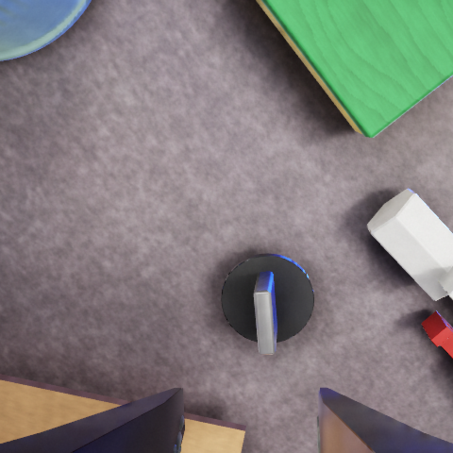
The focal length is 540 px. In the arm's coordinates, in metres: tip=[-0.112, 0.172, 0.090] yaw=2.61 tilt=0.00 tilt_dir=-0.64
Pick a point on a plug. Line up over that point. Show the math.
Plug: pixel (279, 302)
Going straight down, the gripper lands at: (261, 326)
Offset right in the picture ≈ 0.004 m
Offset up in the picture ≈ 0.000 m
Picture right, in the arm's axes = (cos(yaw), sin(yaw)) = (cos(2.61), sin(2.61)) = (-0.862, 0.507)
Picture up, in the arm's axes = (-sin(yaw), cos(yaw)) = (-0.507, -0.862)
Move = offset right · picture right + offset up · picture up = 0.004 · (-0.862, 0.507) + 0.000 · (-0.507, -0.862) = (-0.003, 0.002) m
New position = tip + move = (-0.112, 0.172) + (-0.003, 0.002) = (-0.115, 0.174) m
Distance to move = √((-0.003)² + 0.002²) = 0.004 m
Lined up before moving (within 0.02 m)? 0.004 < 0.02, so yes
